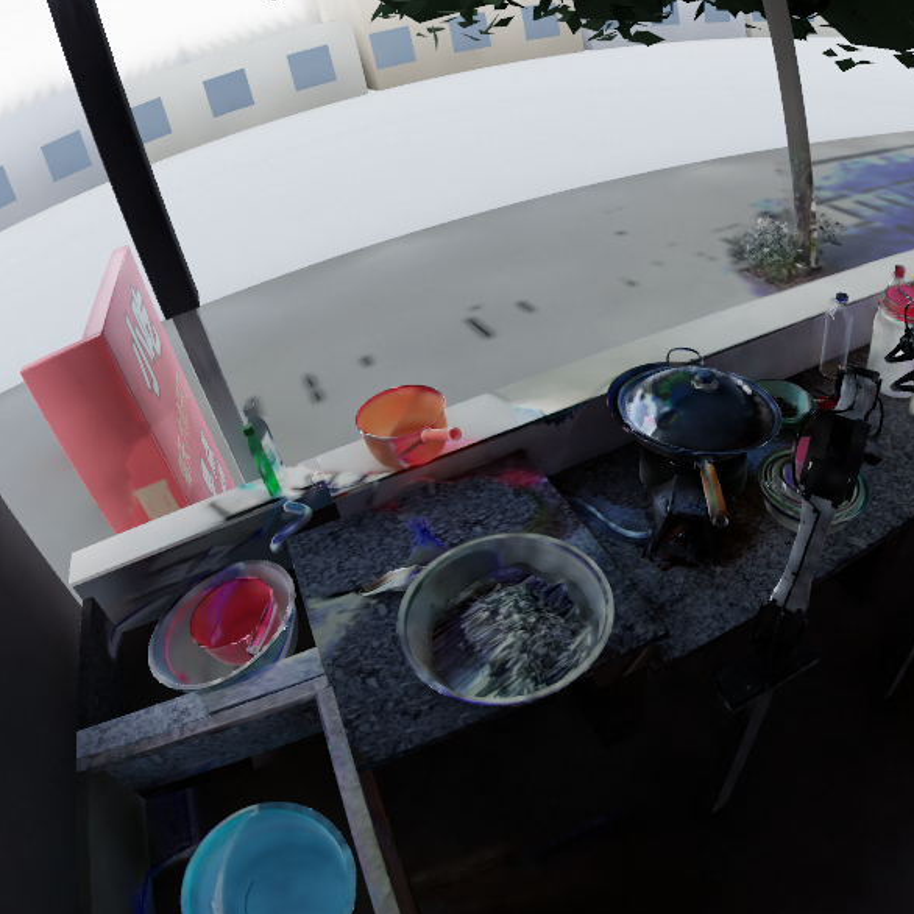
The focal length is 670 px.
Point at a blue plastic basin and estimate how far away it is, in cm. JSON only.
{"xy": [236, 906], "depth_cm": 102.8}
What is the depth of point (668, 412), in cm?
129.0
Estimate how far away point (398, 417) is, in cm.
155.1
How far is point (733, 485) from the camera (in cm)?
135.8
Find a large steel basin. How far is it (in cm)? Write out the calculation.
Position in the image: (521, 546)
Endpoints: (398, 641), (612, 598)
Apparent size = √((612 − 398)² + (641 − 598)²) = 218 px
Real size ≈ 35.0 cm
Depth = focal length × real size ÷ apparent size = 670 × 35.0 ÷ 218 = 107.6 cm
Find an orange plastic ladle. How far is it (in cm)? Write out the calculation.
Position in the image: (407, 423)
Endpoints: (366, 445), (446, 406)
Apparent size = √((446 − 366)² + (445 − 406)²) = 89 px
Real size ≈ 18.8 cm
Depth = focal length × real size ÷ apparent size = 670 × 18.8 ÷ 89 = 141.5 cm
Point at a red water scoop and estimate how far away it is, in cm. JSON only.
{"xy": [237, 630], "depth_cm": 142.8}
